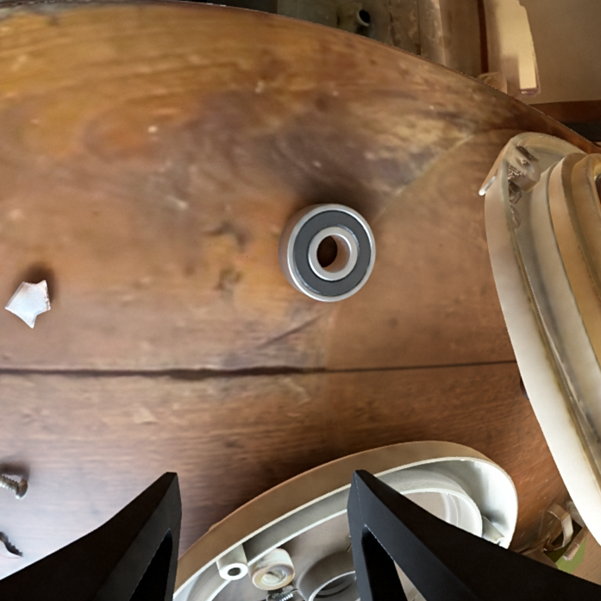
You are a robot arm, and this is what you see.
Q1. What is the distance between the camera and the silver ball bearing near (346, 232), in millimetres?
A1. 129 millimetres.

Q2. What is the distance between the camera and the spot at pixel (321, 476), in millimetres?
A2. 124 millimetres.

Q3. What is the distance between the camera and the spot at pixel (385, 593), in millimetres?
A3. 71 millimetres.

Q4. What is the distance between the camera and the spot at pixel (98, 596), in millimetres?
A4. 36 millimetres.

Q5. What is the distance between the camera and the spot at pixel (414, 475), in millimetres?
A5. 151 millimetres.

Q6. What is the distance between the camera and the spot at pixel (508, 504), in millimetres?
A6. 172 millimetres.

